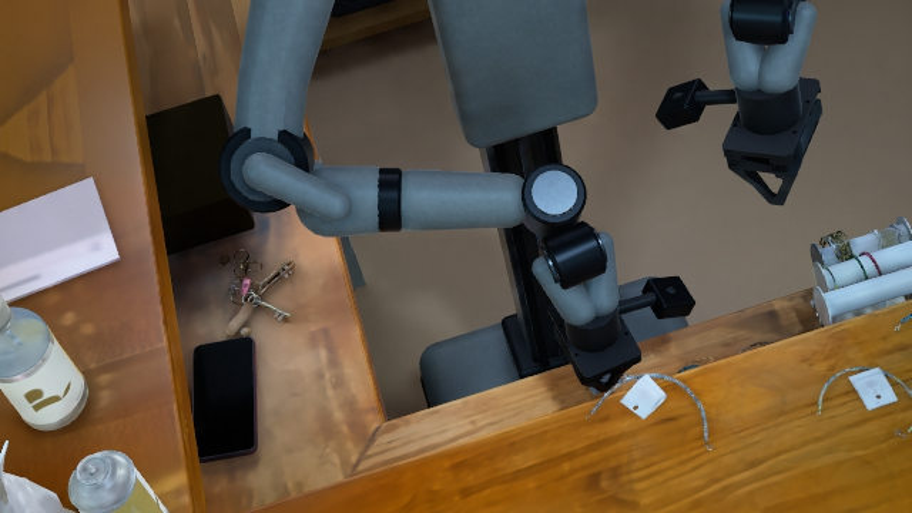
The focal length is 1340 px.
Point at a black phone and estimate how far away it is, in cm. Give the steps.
Location: (224, 396)
Edges: (192, 399), (257, 399)
Size in pixels = 257 - 192 = 65 px
True size ~ 8.0 cm
Distance from the camera = focal length * true size / size in pixels = 1340 * 8.0 / 65 = 164.9 cm
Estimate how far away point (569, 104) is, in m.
1.601
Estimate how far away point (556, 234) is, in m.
1.335
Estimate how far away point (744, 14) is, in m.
1.179
